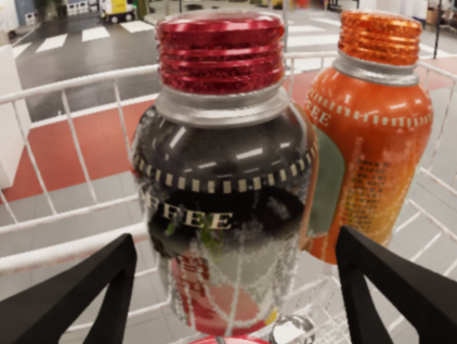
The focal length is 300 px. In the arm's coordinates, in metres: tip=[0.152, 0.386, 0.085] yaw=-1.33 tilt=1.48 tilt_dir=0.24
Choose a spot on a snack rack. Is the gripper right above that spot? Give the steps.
Snack rack: pixel (388, 2)
Spot straight below the gripper: (234, 300)
Offset right in the image ≈ 0.116 m
Offset up in the image ≈ 0.134 m
Image right, in the arm's axes = (cos(yaw), sin(yaw)) = (cos(-1.33), sin(-1.33)) = (0.238, -0.971)
Image up, in the arm's axes = (-sin(yaw), cos(yaw)) = (0.971, 0.238)
Move = offset right × image right + offset up × image up = 0.116 × (0.238, -0.971) + 0.134 × (0.971, 0.238) = (0.158, -0.081) m
Goal = tip + move = (0.152, 0.386) + (0.158, -0.081) = (0.310, 0.305) m
Length of the move = √(0.158² + (-0.081)²) = 0.178 m
Lined up (within 0.02 m)? 0.178 ≥ 0.02, so no
